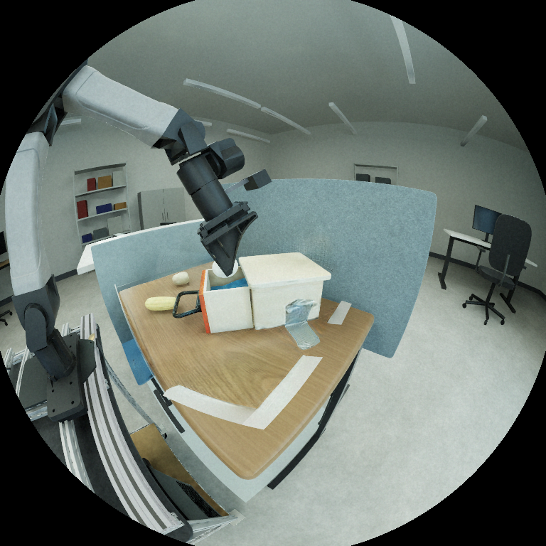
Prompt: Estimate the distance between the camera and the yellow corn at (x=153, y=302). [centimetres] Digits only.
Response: 38.4

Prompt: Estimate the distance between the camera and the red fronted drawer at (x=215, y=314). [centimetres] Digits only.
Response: 33.1

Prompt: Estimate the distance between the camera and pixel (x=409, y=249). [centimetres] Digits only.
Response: 31.9

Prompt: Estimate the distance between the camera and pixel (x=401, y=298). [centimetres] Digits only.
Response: 35.4

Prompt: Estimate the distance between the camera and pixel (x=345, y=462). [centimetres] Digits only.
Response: 49.0

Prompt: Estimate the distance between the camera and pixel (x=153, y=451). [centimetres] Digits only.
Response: 39.2

